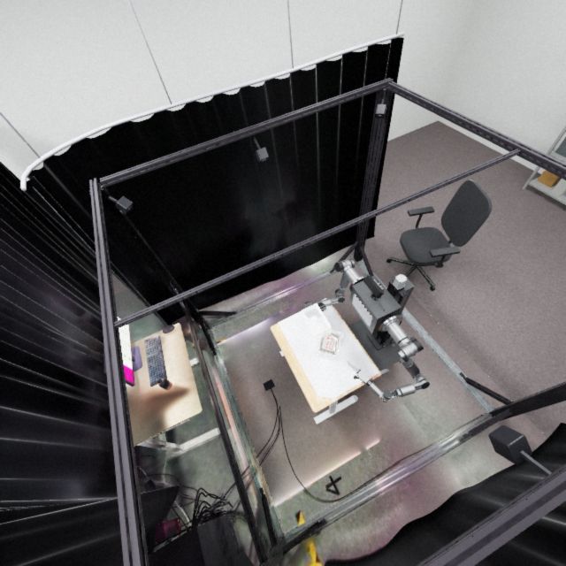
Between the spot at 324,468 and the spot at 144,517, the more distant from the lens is the spot at 324,468.
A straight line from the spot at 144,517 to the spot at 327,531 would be one hundred thirty-six centimetres long.
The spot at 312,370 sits two hundred twenty-one centimetres from the camera.
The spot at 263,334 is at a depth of three hundred fourteen centimetres.
